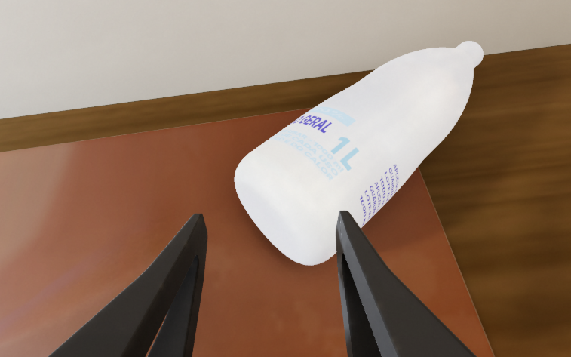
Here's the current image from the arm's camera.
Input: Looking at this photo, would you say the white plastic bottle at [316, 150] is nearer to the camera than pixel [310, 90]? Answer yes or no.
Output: Yes.
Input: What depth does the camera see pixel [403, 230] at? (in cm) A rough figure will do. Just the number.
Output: 24
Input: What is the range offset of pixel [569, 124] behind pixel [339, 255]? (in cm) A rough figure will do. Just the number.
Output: 17
